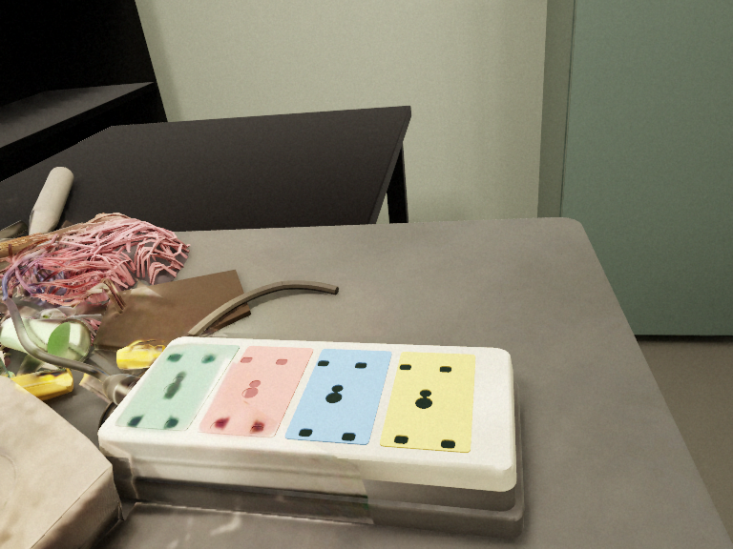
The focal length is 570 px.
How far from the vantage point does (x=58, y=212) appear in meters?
0.777

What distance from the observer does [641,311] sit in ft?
4.727

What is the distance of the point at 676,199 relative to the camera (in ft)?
4.229

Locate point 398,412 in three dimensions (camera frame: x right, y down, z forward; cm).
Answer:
(1.5, 6.5, 26.7)

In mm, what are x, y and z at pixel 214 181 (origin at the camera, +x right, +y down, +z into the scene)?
(-237, -145, 885)

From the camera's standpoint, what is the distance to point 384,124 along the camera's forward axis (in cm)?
108.3

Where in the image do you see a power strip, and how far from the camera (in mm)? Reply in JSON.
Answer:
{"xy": [378, 430], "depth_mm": 259}

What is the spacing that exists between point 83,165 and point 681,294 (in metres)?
1.370

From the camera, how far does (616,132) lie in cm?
123.7

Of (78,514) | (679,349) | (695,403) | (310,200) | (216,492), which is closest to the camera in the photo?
(78,514)

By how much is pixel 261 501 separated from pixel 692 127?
4.165 ft

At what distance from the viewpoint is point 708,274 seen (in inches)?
53.73

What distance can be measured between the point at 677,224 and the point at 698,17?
1.457 ft

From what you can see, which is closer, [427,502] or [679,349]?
[427,502]

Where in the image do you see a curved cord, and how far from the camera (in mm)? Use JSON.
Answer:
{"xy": [279, 286], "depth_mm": 447}

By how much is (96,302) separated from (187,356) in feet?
0.633

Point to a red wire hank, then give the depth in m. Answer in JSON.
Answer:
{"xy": [99, 266], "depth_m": 0.468}

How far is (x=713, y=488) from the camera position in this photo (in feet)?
3.635

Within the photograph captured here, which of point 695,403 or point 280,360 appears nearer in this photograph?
point 280,360

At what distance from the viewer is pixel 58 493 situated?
0.249 m
